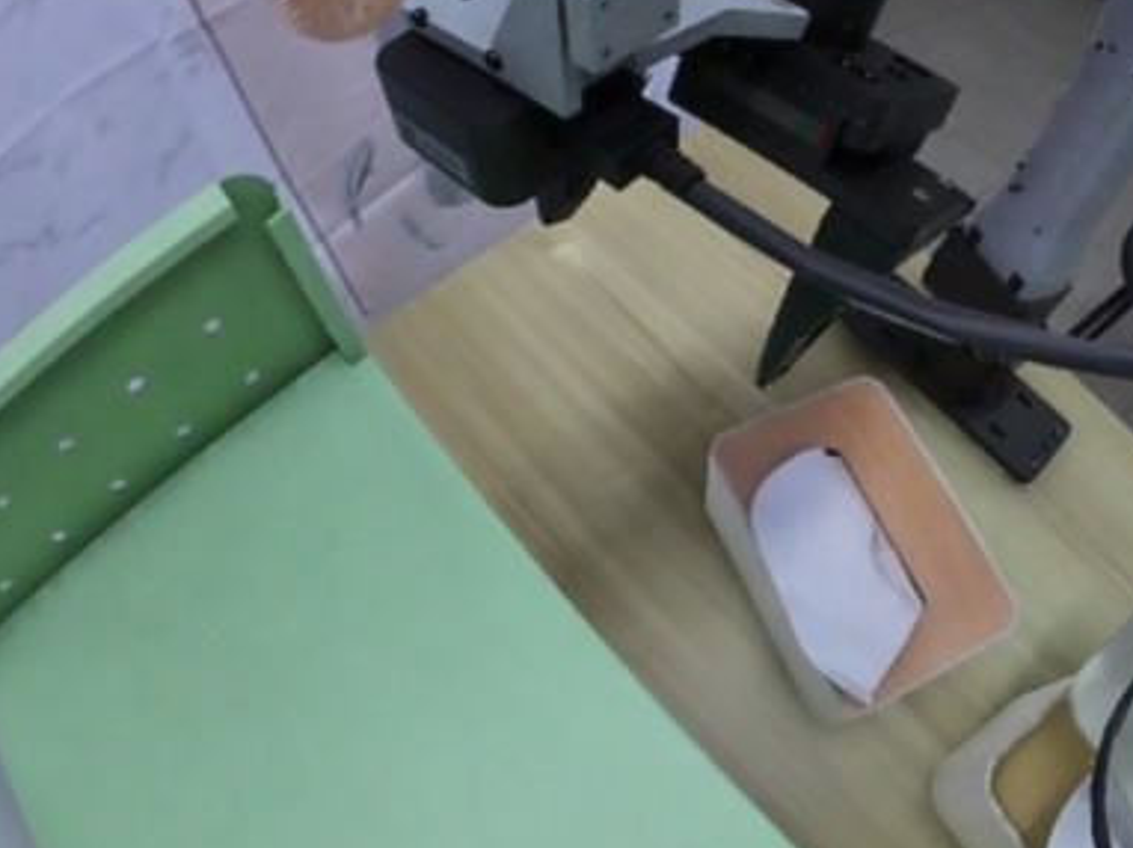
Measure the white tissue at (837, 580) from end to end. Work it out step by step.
Real size ≈ 12.2 cm
Edges: (777, 471), (886, 668)
Apparent size = √((886 - 777)² + (668 - 471)²) = 225 px
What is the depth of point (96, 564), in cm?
20.9
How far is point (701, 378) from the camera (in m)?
0.564
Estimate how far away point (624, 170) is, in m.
0.127
